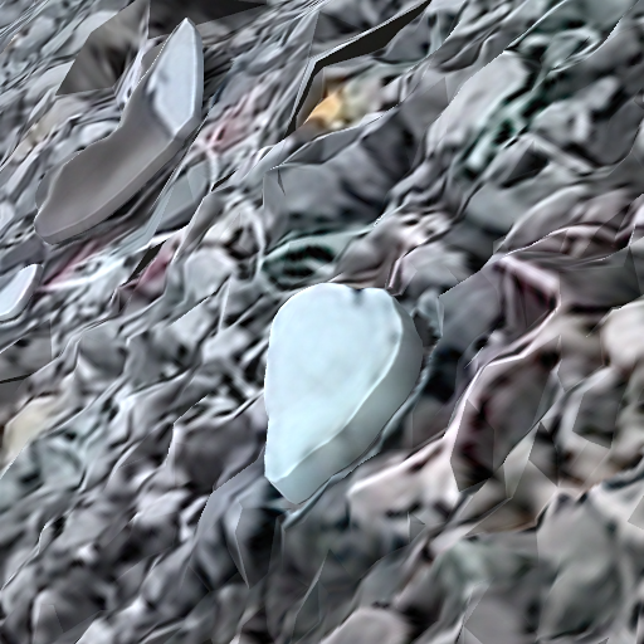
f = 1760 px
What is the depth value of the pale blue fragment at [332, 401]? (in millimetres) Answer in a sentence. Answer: From the viewpoint of this photo, the pale blue fragment at [332, 401] is 403 millimetres away.
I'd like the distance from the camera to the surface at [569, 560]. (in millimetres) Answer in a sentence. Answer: The surface at [569, 560] appears at a camera distance of 334 millimetres.
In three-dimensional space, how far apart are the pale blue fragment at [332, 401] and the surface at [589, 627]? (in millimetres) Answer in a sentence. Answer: A string stretched from the pale blue fragment at [332, 401] to the surface at [589, 627] would measure 98 millimetres.
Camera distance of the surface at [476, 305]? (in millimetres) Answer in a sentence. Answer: The estimated depth of the surface at [476, 305] from the camera is 401 millimetres.
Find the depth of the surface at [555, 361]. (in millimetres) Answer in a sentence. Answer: In this image, the depth of the surface at [555, 361] is roughly 378 millimetres.
